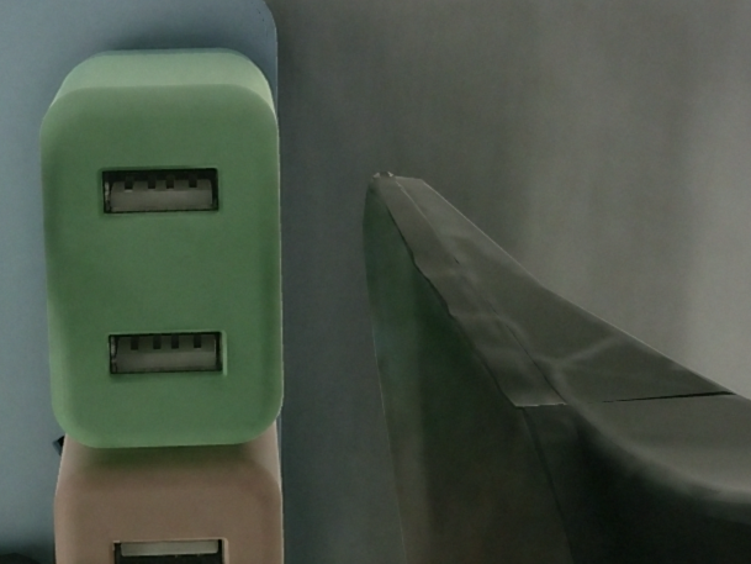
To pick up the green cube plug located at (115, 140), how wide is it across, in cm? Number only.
2.6
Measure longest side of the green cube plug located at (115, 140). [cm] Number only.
4.8
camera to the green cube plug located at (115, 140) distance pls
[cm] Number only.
14.5
